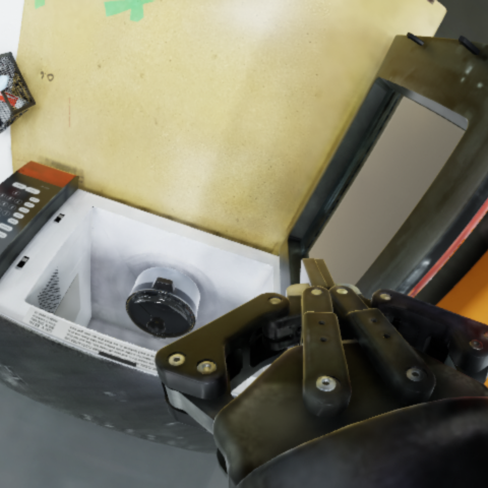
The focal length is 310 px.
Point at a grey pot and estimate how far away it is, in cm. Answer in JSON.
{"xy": [166, 280], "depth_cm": 45.6}
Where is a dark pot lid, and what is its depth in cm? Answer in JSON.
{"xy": [178, 316], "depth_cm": 47.4}
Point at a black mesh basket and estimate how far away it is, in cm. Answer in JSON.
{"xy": [15, 112], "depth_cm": 33.3}
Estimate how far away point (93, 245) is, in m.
0.486
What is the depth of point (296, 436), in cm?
6.2
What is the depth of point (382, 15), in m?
0.300
